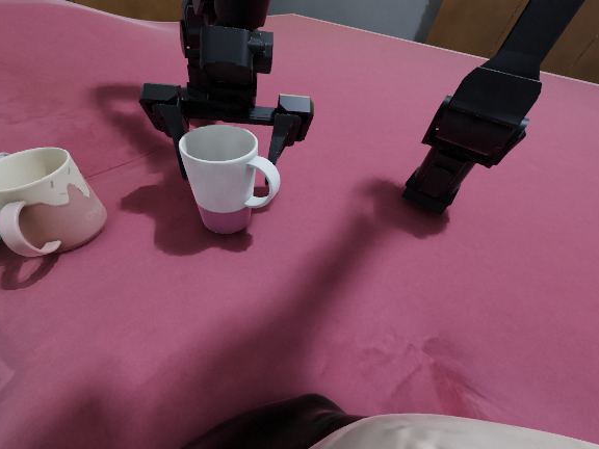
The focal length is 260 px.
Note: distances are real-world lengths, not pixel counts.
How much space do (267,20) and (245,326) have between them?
5.517 ft

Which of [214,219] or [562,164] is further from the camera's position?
[562,164]

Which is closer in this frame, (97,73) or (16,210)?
(16,210)

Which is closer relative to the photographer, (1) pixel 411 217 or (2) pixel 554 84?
(1) pixel 411 217

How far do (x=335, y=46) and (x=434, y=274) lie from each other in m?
1.160

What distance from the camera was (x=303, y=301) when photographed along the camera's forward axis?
262mm

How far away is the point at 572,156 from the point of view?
631mm

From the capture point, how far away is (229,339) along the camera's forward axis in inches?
8.94

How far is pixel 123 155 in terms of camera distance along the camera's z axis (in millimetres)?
430

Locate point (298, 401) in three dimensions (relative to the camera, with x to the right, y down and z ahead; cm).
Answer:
(-0.3, 13.7, 20.1)

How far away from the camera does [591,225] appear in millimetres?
448

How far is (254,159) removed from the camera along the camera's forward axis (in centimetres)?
25.5

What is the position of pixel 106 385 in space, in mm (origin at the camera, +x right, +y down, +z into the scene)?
(-155, 128, 190)

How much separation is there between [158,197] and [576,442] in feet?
1.315

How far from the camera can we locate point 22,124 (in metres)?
0.391

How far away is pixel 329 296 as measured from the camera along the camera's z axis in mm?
270
